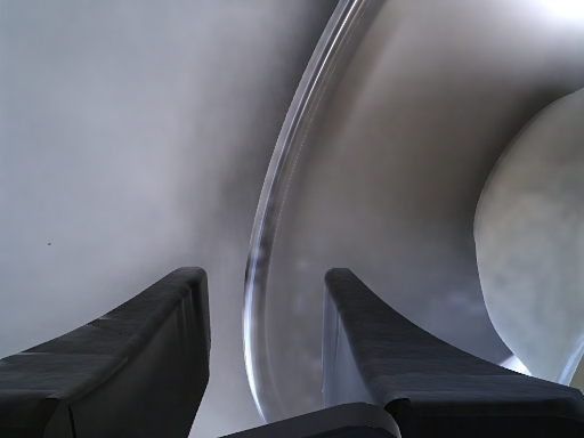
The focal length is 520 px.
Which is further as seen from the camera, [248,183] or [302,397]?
[302,397]

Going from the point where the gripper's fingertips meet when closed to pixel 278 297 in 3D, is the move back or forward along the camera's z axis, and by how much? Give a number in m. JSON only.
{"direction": "forward", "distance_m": 0.019}

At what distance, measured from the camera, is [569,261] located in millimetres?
124

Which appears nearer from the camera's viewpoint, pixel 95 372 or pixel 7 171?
pixel 95 372

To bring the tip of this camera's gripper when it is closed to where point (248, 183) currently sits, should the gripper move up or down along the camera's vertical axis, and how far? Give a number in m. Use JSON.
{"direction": "up", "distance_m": 0.030}

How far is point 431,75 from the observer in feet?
0.434

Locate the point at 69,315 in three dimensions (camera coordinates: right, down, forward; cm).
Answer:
(-4.9, 2.1, 11.4)

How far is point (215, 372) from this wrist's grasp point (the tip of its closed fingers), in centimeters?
4.0

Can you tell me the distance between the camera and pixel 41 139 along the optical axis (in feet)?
0.304

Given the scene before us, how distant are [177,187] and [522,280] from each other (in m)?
0.092

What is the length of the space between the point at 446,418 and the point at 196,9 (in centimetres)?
8.1

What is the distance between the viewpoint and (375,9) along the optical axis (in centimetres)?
11.1

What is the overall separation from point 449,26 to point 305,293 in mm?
79

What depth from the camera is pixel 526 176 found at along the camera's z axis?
141 millimetres

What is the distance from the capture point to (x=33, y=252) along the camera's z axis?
0.336 ft

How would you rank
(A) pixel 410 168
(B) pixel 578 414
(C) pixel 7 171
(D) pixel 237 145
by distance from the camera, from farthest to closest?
(A) pixel 410 168
(D) pixel 237 145
(C) pixel 7 171
(B) pixel 578 414

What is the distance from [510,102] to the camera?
6.07 inches

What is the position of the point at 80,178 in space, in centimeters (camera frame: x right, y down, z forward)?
(-4.0, -0.8, 10.0)

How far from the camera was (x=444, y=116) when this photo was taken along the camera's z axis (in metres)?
0.142

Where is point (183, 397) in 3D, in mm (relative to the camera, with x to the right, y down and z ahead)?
(-20, 33, 96)

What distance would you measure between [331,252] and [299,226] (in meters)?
0.017

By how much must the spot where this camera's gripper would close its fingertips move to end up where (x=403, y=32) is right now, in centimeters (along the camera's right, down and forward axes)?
(3.2, -6.5, 0.1)

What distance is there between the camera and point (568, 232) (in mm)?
125

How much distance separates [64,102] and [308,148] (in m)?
0.053

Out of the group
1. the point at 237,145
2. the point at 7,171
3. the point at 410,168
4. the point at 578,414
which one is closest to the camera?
the point at 578,414

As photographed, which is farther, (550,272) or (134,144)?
(550,272)
